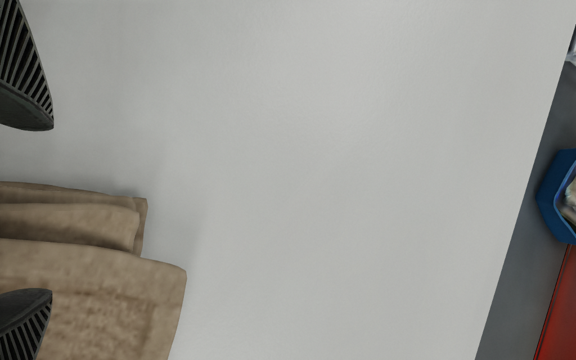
1. gripper has to go left to reach the spot at pixel (370, 8)? Yes or no?
No
2. Give me the in-plane correction for aiming the gripper at the spot at pixel (225, 27). Give it in centimetres. Round it.
3 cm to the right; 9 cm up
3. Robot, how far forward along the approach axis is the spot at pixel (225, 27) from your fingertips? Give it in centimetres. Round it.
13 cm
